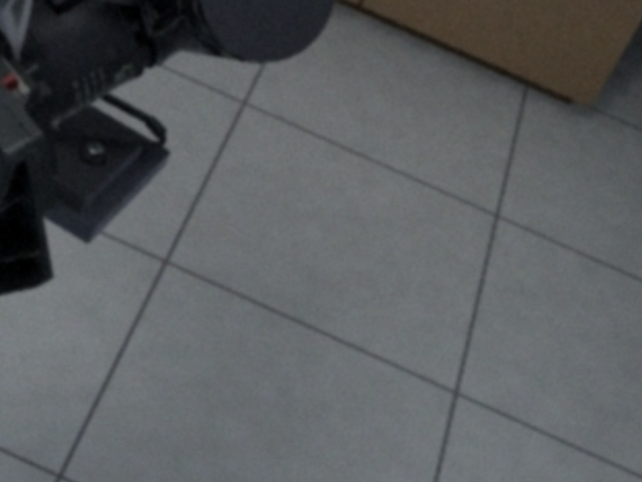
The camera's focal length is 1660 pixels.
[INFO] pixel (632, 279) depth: 8.0 feet
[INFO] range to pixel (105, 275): 6.7 feet
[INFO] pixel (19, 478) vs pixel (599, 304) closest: pixel (19, 478)
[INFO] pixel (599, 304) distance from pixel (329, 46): 2.0 feet
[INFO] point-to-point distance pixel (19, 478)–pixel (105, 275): 1.2 feet
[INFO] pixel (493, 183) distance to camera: 8.2 feet
